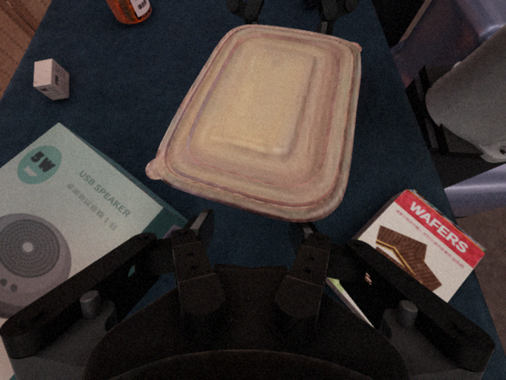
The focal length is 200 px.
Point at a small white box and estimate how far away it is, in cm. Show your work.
Position in the image: (55, 80)
Opposite edges: (51, 58), (51, 99)
Size in the image = 99 − 58 = 41 px
Real size ≈ 6.7 cm
Distance from the camera = focal length × real size ÷ size in the image = 200 × 6.7 ÷ 41 = 32.7 cm
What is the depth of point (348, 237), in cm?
26.2
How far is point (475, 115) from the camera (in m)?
0.273
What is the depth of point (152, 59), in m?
0.384
